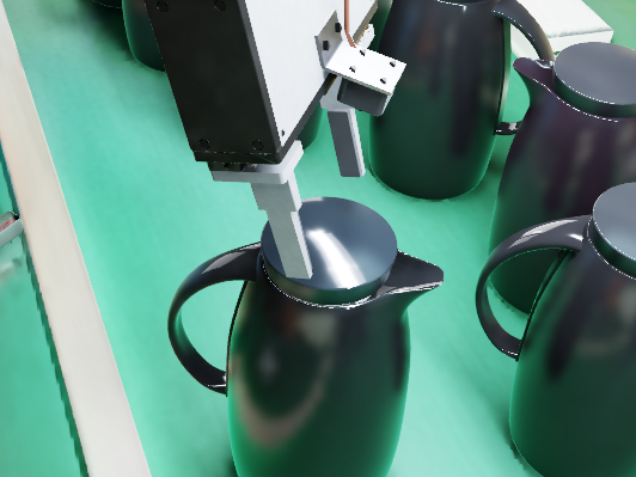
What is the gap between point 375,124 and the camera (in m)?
0.944

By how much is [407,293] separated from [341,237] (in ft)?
0.161

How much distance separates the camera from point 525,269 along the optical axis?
831 mm

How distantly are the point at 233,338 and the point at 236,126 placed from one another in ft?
0.709

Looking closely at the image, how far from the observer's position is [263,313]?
0.613m

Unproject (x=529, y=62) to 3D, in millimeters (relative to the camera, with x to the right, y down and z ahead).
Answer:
(156, -130, 790)

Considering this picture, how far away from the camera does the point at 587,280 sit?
64.4cm

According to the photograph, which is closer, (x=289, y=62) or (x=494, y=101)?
(x=289, y=62)

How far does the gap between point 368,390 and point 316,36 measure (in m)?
0.225

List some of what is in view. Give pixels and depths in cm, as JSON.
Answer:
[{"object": "lidded kettle", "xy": [593, 433], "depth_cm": 69.0}]

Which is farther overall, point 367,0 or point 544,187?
point 544,187

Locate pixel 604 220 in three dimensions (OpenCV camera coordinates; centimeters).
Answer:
(17.1, -1.1, 63.8)

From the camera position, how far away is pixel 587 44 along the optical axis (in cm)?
78.2

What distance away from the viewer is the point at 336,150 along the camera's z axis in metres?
0.614

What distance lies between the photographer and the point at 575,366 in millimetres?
667

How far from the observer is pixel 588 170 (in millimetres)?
758

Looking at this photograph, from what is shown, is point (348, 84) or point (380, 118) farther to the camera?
point (380, 118)

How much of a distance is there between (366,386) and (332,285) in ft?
0.251
